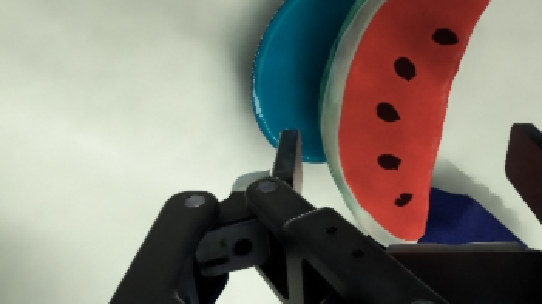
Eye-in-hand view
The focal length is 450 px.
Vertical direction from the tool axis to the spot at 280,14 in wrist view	up
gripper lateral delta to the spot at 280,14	left: 4.7 centimeters
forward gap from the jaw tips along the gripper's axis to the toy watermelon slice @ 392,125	0.9 centimeters
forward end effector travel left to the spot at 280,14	2.4 centimeters
